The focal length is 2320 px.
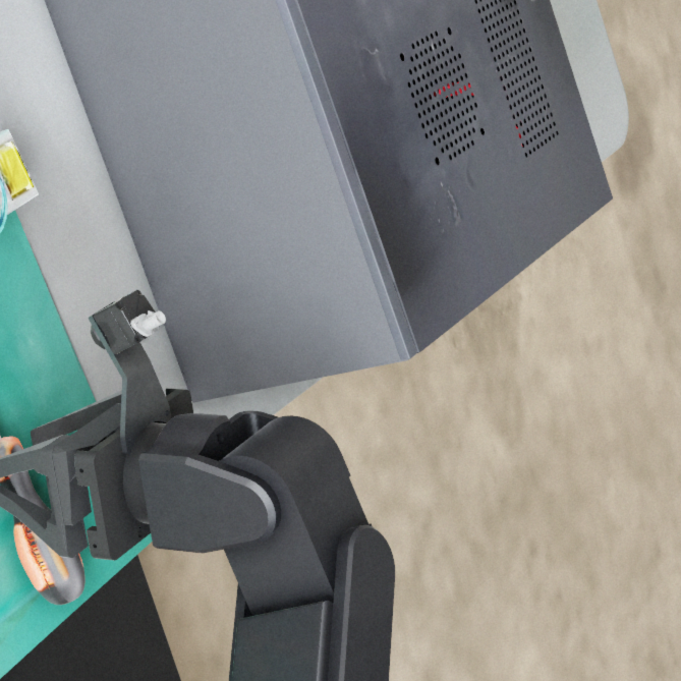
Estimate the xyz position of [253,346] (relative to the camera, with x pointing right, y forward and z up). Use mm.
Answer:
(-56, 1496, -4)

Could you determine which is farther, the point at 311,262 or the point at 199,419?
the point at 311,262

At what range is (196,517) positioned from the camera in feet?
4.11

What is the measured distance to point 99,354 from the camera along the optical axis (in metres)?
1.46

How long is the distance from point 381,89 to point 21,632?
40.8 cm

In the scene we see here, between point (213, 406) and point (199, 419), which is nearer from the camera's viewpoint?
point (199, 419)

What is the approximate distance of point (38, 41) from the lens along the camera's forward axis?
1467mm

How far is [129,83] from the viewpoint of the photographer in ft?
4.82

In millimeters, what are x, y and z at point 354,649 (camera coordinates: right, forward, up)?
(8, 1221, -163)

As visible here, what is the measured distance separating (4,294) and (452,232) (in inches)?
11.92

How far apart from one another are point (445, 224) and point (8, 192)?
11.91 inches

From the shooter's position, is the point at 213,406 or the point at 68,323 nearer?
the point at 68,323

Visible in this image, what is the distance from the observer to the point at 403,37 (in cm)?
150.5

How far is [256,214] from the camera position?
1.46 m

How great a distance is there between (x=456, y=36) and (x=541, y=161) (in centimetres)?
12.4

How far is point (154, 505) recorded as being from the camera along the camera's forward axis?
4.141ft

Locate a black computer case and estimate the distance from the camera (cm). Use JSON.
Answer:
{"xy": [367, 180], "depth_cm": 143.7}

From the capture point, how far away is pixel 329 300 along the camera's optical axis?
4.778 feet
